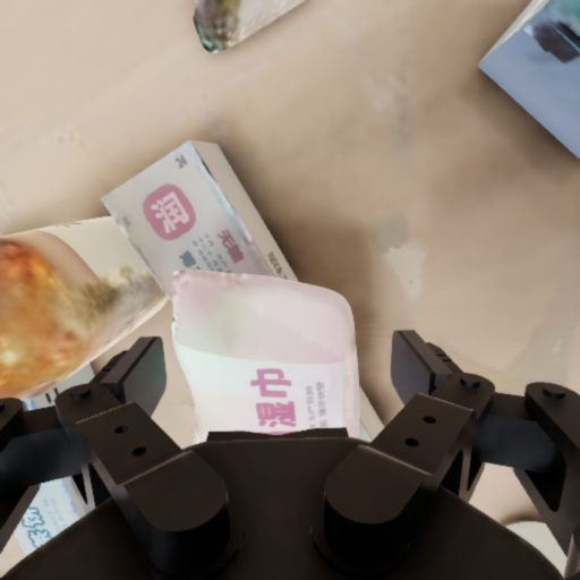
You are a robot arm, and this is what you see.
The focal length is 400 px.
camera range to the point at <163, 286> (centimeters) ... 22
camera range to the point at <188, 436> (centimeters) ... 29
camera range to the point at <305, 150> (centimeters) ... 22
